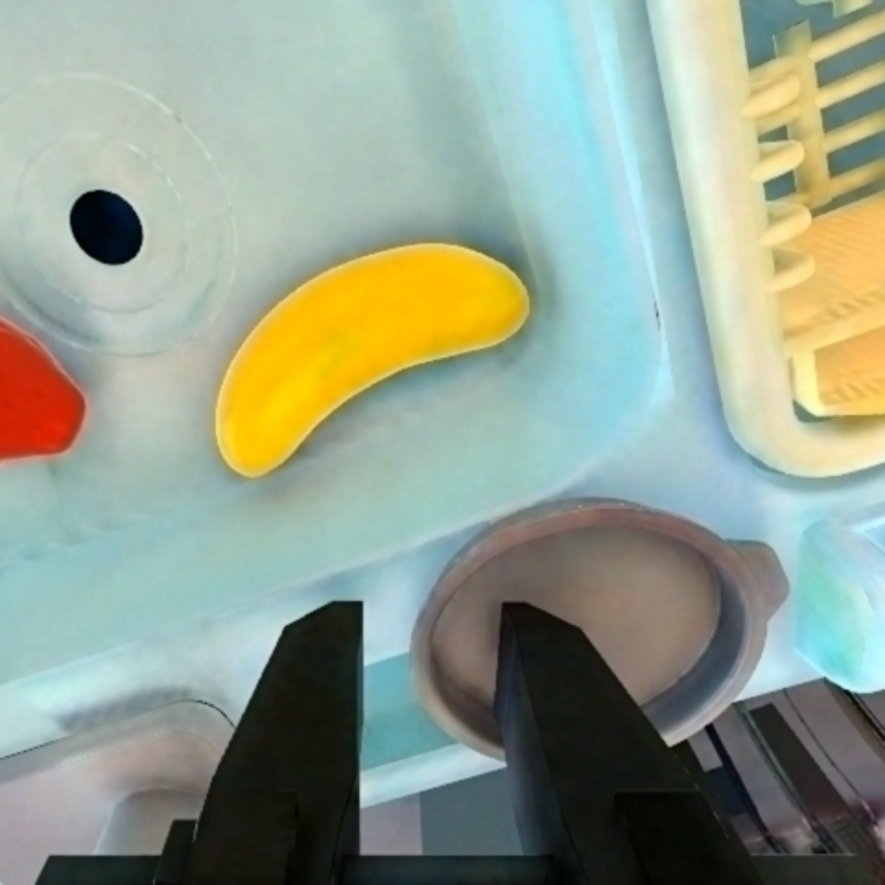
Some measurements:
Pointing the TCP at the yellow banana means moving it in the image up.
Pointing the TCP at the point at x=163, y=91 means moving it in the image up.
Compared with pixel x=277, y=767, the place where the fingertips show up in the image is higher.
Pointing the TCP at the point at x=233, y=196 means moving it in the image up.
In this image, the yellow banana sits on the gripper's left.
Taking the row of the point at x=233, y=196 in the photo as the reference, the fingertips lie below it.
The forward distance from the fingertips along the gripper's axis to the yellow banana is 40 mm.
